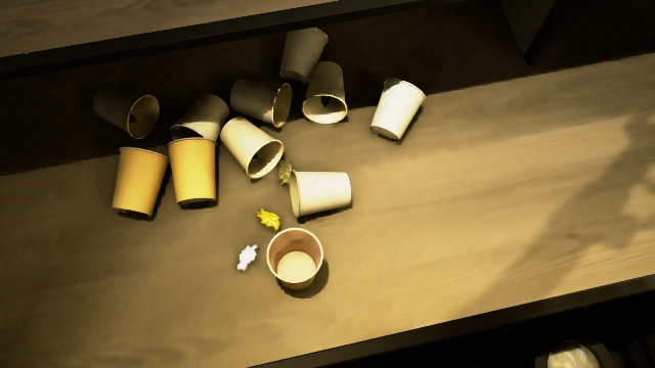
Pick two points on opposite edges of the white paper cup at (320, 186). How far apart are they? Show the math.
Real size ≈ 6.2 cm
Edges: (320, 171), (320, 211)
Size in the image = 211 - 171 = 40 px
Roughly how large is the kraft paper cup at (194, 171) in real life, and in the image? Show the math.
Real size ≈ 10.4 cm
Edges: (190, 137), (198, 202)
Size in the image = √((198 - 190)² + (202 - 137)²) = 65 px
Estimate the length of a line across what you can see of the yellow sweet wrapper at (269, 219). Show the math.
Real size ≈ 4.6 cm
Edges: (256, 212), (281, 225)
Size in the image = √((281 - 256)² + (225 - 212)²) = 28 px
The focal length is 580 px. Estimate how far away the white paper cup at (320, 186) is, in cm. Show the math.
Distance = focal length · real size / size in the image = 580 · 6.2 / 40 = 89.9 cm
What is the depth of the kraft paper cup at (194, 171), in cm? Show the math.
Distance = focal length · real size / size in the image = 580 · 10.4 / 65 = 92.8 cm
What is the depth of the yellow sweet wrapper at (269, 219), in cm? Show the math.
Distance = focal length · real size / size in the image = 580 · 4.6 / 28 = 95.3 cm
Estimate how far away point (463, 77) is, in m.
1.028
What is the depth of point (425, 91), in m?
1.015
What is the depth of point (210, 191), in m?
0.892
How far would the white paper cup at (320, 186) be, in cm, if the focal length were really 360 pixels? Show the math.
Distance = focal length · real size / size in the image = 360 · 6.2 / 40 = 55.8 cm
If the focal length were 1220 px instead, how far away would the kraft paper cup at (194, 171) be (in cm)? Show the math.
Distance = focal length · real size / size in the image = 1220 · 10.4 / 65 = 195.2 cm
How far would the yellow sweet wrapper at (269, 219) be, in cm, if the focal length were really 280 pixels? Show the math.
Distance = focal length · real size / size in the image = 280 · 4.6 / 28 = 46.0 cm
